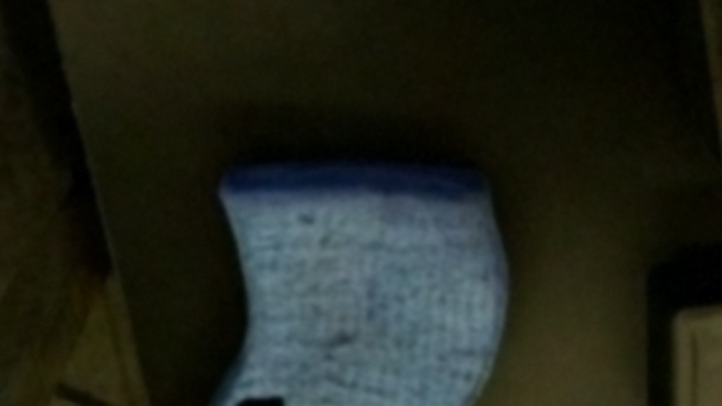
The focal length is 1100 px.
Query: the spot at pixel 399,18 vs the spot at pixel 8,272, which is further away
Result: the spot at pixel 8,272
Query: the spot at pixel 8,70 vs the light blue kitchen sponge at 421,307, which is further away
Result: the spot at pixel 8,70
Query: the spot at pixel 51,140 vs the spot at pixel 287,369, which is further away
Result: the spot at pixel 51,140
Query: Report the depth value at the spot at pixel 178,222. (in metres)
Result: 0.282 m
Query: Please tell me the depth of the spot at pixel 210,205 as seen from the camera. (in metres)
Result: 0.280 m
